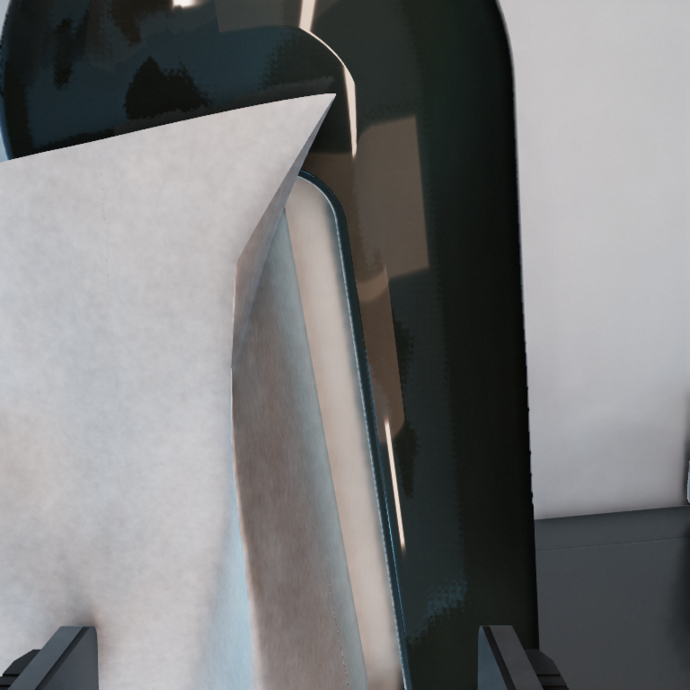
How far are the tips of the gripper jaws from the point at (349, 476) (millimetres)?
About 65 millimetres straight-line.

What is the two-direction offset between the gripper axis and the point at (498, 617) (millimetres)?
You'd move 57 millimetres right and 10 millimetres down.

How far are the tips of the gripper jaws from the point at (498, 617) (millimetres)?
About 71 millimetres straight-line.

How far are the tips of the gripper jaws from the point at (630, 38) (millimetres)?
About 284 millimetres straight-line.

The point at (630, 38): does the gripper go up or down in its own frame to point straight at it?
Move up.

